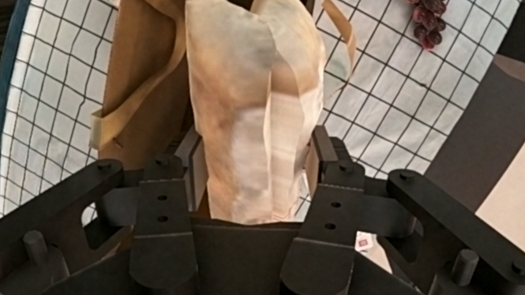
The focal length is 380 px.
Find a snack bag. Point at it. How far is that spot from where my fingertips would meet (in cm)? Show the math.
Where the fingertips would meet: pixel (258, 149), depth ≈ 15.5 cm
Snack bag: pixel (240, 61), depth ≈ 11.3 cm
Forward = object depth - fingertip depth = 11.3 - 15.5 = -4.2 cm
Right of the fingertips ≈ -0.5 cm
Down from the fingertips ≈ -3.2 cm
Straight-line distance = sqrt(forward^2 + right^2 + down^2) = sqrt((-4.2)^2 + (-0.5)^2 + (-3.2)^2) = 5.3 cm
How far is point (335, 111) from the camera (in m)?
0.532
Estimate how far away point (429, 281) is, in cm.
8.7
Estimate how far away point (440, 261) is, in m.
0.084
